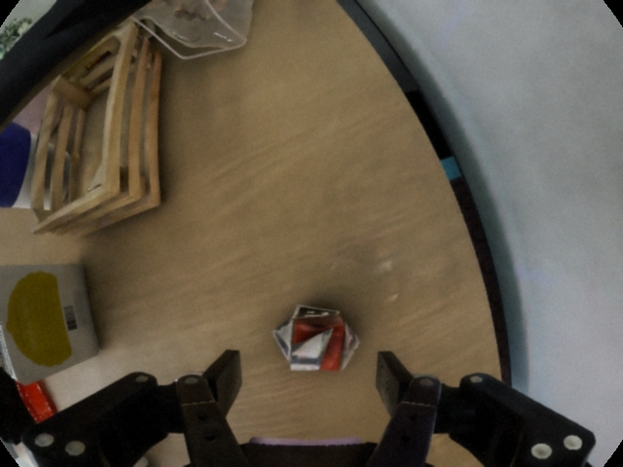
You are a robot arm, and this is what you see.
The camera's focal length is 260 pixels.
<question>what depth is the wooden crate at column 111, row 125 at
A) 7 cm B) 12 cm</question>
<answer>B</answer>
<question>From the camera's point of view, which is nearer: the small red box at column 326, row 326 or pixel column 479, row 186?
A) the small red box at column 326, row 326 B) pixel column 479, row 186</question>
<answer>A</answer>
<question>Can you tell how far pixel column 585, row 312 is from the camera?
A) 11 cm B) 20 cm</question>
<answer>A</answer>
